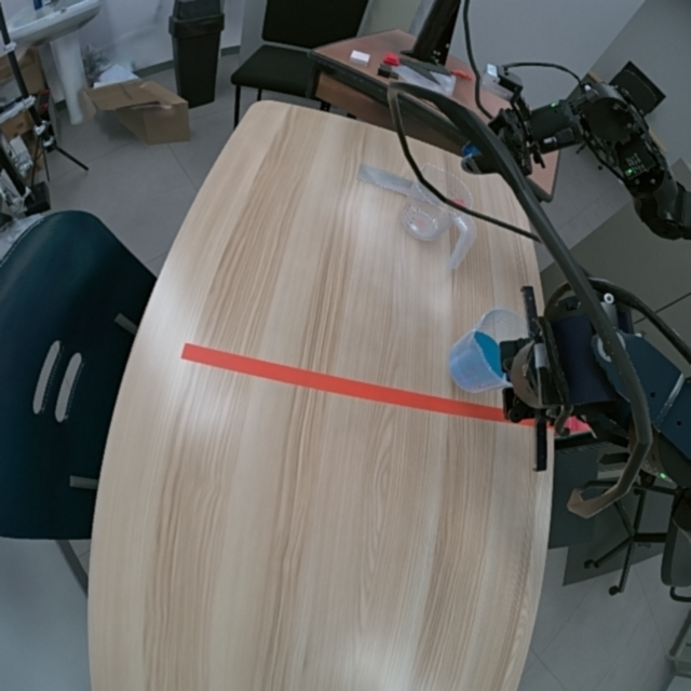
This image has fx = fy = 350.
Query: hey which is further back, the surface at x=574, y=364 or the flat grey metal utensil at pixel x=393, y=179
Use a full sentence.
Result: Of the surface at x=574, y=364 and the flat grey metal utensil at pixel x=393, y=179, the one sitting further away is the flat grey metal utensil at pixel x=393, y=179.
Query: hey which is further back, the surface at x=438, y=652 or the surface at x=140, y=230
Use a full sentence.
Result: Of the surface at x=438, y=652 and the surface at x=140, y=230, the one sitting further away is the surface at x=140, y=230.
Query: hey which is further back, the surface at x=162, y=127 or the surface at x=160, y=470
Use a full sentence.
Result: Of the surface at x=162, y=127 and the surface at x=160, y=470, the one sitting further away is the surface at x=162, y=127.
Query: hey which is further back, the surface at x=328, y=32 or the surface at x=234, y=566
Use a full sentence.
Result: Of the surface at x=328, y=32 and the surface at x=234, y=566, the one sitting further away is the surface at x=328, y=32.
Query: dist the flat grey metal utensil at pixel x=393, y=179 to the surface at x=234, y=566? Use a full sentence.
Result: The flat grey metal utensil at pixel x=393, y=179 and the surface at x=234, y=566 sit about 24.1 inches from each other.
